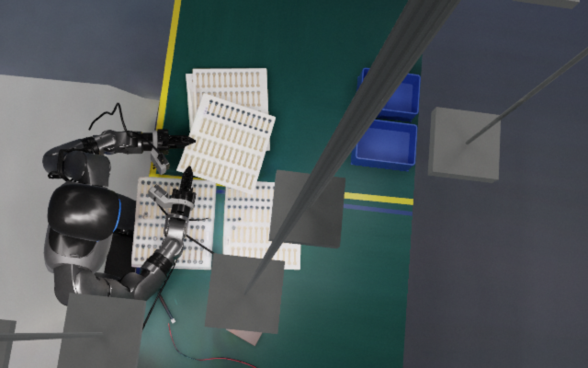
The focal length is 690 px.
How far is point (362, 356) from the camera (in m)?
1.884
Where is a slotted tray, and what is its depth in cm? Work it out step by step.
Location: (230, 131)
Opposite edges: (190, 131), (264, 155)
Span in pixels = sqrt((264 - 190)^2 + (155 - 131)^2) = 78 px
True span ≈ 21.2 cm
Distance from the camera = focal length * true span / span in pixels = 690 * 21.2 / 78 = 187.5 cm
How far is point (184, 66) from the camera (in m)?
2.003
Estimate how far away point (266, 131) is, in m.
1.938
